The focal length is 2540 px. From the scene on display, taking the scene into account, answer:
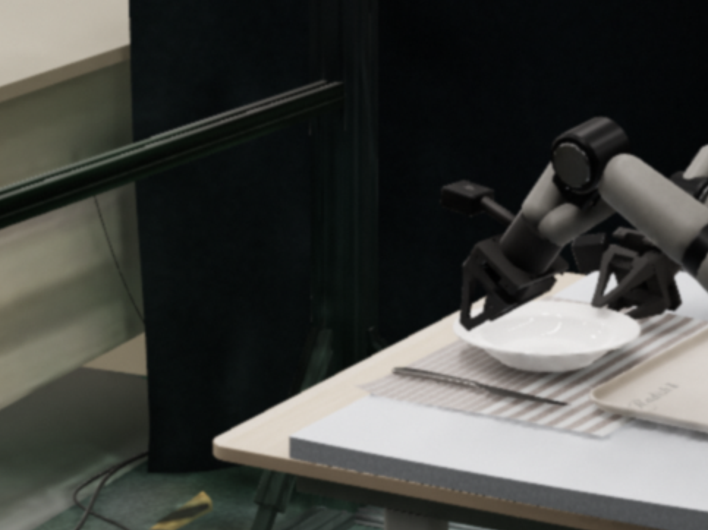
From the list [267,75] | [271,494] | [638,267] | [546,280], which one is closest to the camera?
[546,280]

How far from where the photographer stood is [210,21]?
4201 millimetres

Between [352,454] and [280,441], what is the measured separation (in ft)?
0.392

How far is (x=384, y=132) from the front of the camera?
432.5 cm

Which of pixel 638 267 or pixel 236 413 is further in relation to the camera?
pixel 236 413

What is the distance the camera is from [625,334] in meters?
2.827

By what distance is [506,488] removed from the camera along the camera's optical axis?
2.478 meters

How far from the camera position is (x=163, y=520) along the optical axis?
13.733 ft

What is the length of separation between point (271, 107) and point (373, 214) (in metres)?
0.363

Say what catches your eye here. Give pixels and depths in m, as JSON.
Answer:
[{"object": "silver table knife", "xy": [496, 393], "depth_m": 2.713}]

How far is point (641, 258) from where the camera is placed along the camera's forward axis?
2.907 m

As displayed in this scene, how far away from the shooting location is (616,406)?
263.5 cm

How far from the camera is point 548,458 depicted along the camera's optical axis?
8.303ft

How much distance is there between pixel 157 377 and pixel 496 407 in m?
1.753

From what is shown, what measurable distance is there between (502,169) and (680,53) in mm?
374

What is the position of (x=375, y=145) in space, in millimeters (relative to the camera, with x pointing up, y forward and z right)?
(191, 4064, 35)

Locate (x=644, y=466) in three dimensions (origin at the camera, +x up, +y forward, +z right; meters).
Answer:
(-0.199, 2.508, 0.287)
